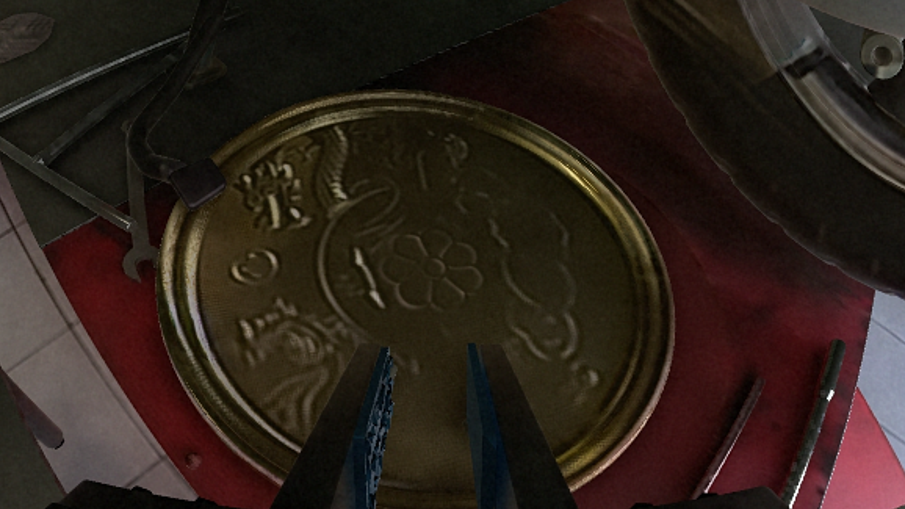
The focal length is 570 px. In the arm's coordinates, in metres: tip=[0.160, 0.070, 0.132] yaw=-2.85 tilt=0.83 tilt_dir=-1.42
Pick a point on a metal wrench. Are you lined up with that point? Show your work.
Metal wrench: pixel (140, 209)
Where the gripper would land if lowered straight down: (397, 479)
Error right in the image ≈ -0.145 m
Error up in the image ≈ 0.124 m
Image right, in the arm's axes = (cos(yaw), sin(yaw)) = (cos(-2.85), sin(-2.85)) = (-0.958, -0.287)
Image up, in the arm's axes = (-sin(yaw), cos(yaw)) = (0.287, -0.958)
Move = error right * image right + error up * image up = -0.145 * (-0.958, -0.287) + 0.124 * (0.287, -0.958) = (0.174, -0.077) m
Goal = tip + move = (0.160, 0.070) + (0.174, -0.077) = (0.334, -0.007) m
Length of the move = sqrt(0.174^2 + (-0.077)^2) = 0.190 m
Lined up (within 0.02 m)? 0.190 >= 0.02, so no
